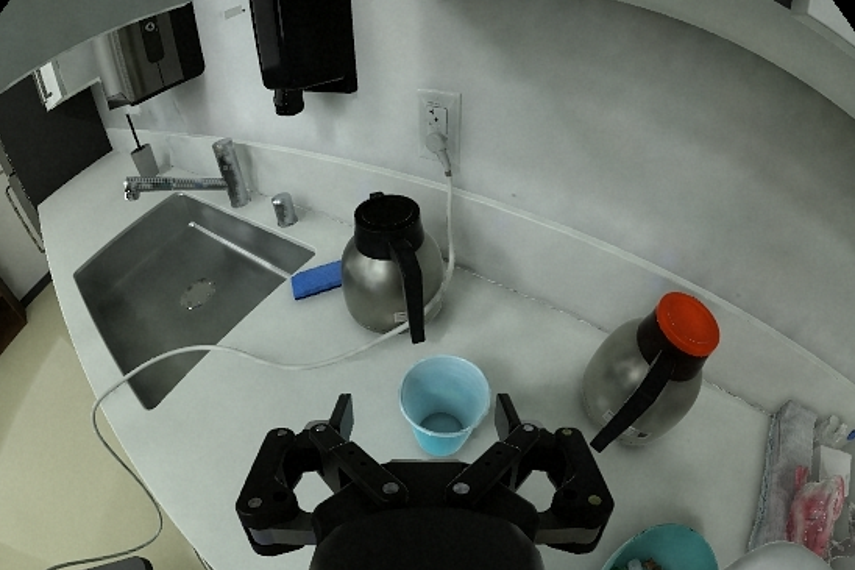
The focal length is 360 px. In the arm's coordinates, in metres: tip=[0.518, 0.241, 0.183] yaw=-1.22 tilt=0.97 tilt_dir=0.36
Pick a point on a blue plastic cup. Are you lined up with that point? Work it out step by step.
Blue plastic cup: pixel (440, 425)
Going straight down, the gripper lands at: (424, 484)
Error right in the picture ≈ 0.021 m
Error up in the picture ≈ 0.078 m
Picture right, in the arm's axes = (cos(yaw), sin(yaw)) = (cos(-1.22), sin(-1.22)) = (0.344, -0.939)
Picture up, in the arm's axes = (-sin(yaw), cos(yaw)) = (0.939, 0.344)
Move = error right × picture right + error up × picture up = 0.021 × (0.344, -0.939) + 0.078 × (0.939, 0.344) = (0.080, 0.007) m
Target = tip + move = (0.518, 0.241) + (0.080, 0.007) = (0.598, 0.248) m
Length of the move = √(0.080² + 0.007²) = 0.080 m
Lined up (within 0.02 m)? 0.080 ≥ 0.02, so no
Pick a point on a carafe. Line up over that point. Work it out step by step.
Carafe: pixel (645, 394)
Going straight down, the gripper lands at: (424, 484)
Error right in the picture ≈ 0.219 m
Error up in the picture ≈ 0.033 m
Picture right, in the arm's axes = (cos(yaw), sin(yaw)) = (cos(-1.22), sin(-1.22)) = (0.344, -0.939)
Picture up, in the arm's axes = (-sin(yaw), cos(yaw)) = (0.939, 0.344)
Move = error right × picture right + error up × picture up = 0.219 × (0.344, -0.939) + 0.033 × (0.939, 0.344) = (0.106, -0.194) m
Target = tip + move = (0.518, 0.241) + (0.106, -0.194) = (0.624, 0.047) m
Length of the move = √(0.106² + (-0.194)²) = 0.221 m
Lined up before the move (within 0.02 m)? 0.221 ≥ 0.02, so no
